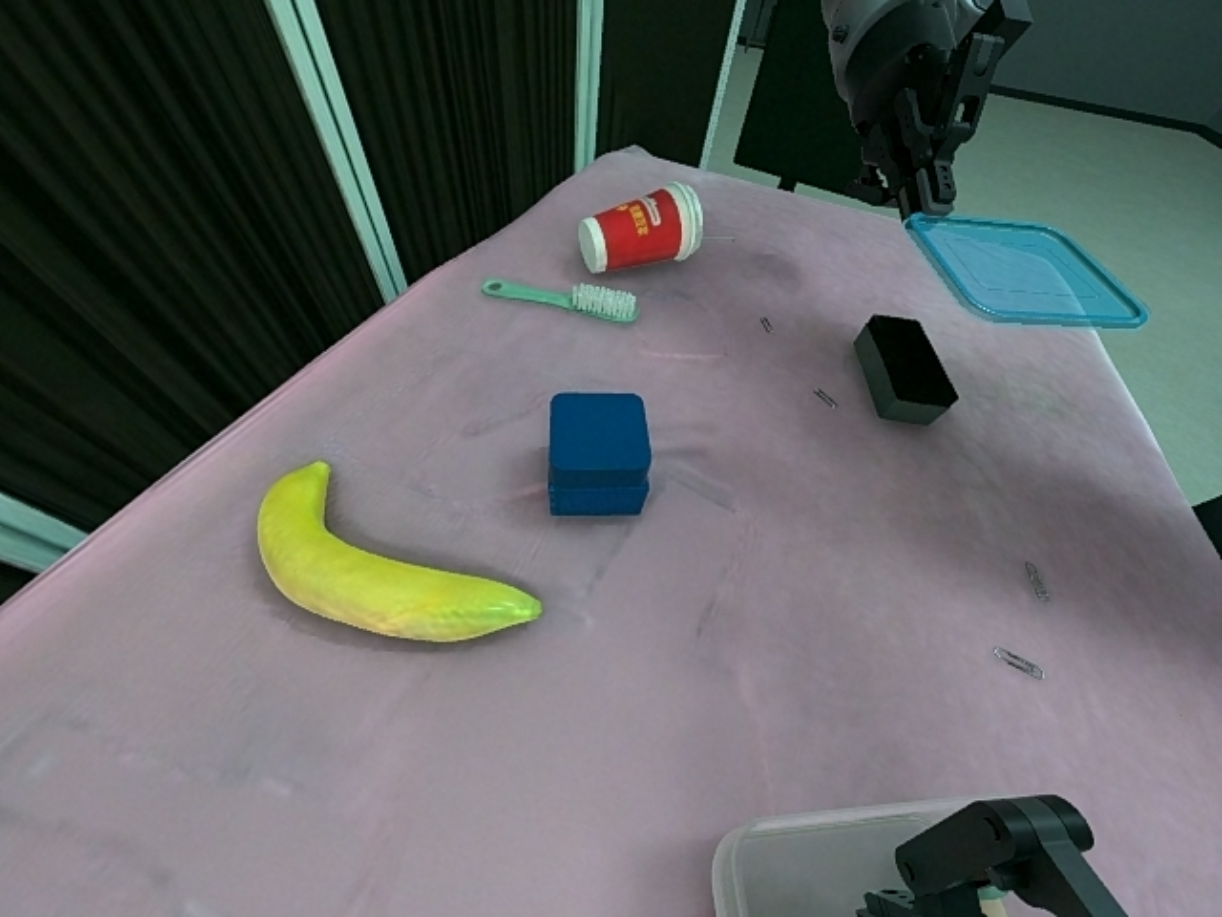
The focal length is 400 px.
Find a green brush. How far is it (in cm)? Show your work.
Position in the image: (577, 300)
Endpoints: (487, 279), (639, 311)
Span in the image = √((639 − 487)² + (311 − 279)²) = 155 px
Physical span ≈ 17.1 cm
Depth = focal length × physical span / span in the image = 400 × 17.1 / 155 = 44.1 cm
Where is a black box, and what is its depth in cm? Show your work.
Position in the image: (888, 346)
Endpoints: (872, 317), (928, 425)
Span in the image = √((928 − 872)² + (425 − 317)²) = 122 px
Physical span ≈ 12.1 cm
Depth = focal length × physical span / span in the image = 400 × 12.1 / 122 = 39.7 cm
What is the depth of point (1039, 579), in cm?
28.5
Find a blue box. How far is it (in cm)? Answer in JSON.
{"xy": [617, 455], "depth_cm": 24.6}
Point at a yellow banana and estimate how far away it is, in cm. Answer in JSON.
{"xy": [342, 587], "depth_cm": 20.7}
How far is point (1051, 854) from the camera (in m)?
0.104
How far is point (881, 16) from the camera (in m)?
0.328
